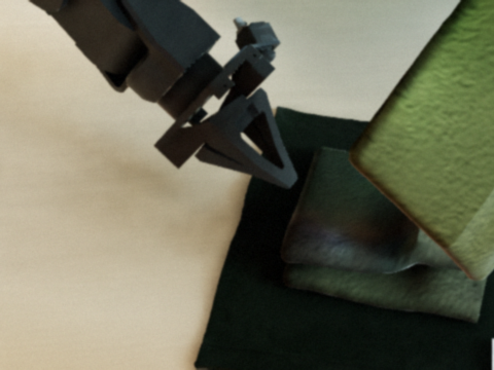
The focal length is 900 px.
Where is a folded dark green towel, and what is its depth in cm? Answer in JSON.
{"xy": [426, 287], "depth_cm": 68.1}
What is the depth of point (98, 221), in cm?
74.7
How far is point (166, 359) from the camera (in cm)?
64.7
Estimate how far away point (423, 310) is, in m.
0.680
